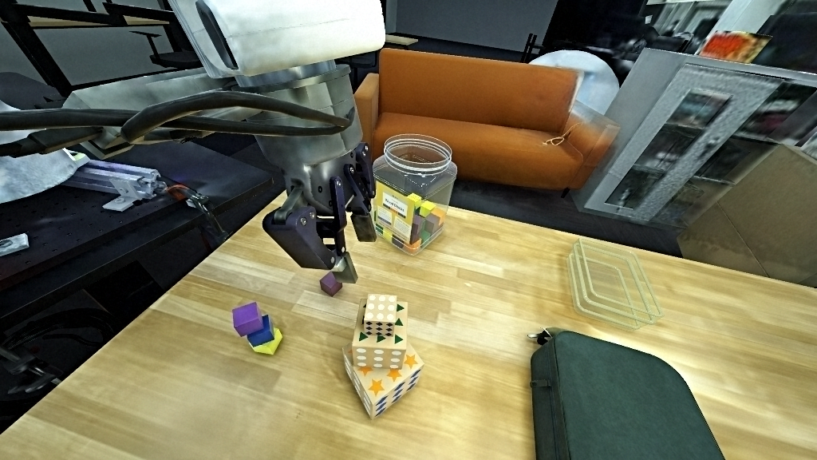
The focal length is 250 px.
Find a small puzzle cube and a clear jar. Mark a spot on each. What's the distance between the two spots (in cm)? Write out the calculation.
Small puzzle cube: at (375, 316), depth ≈ 23.7 cm
Clear jar: at (410, 216), depth ≈ 44.3 cm
Gap in the image plane ≈ 11.0 cm
Depth gap = 44.3 - 23.7 = 20.6 cm
Distance = sqrt(gap in the image plane^2 + depth gap^2) = sqrt(11.0^2 + 20.6^2) = 23.4 cm
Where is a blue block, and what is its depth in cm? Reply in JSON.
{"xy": [262, 339], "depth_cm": 32.0}
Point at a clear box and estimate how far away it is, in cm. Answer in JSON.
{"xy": [609, 291], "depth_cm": 41.2}
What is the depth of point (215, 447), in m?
0.269
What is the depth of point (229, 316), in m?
0.375
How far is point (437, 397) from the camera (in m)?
0.326
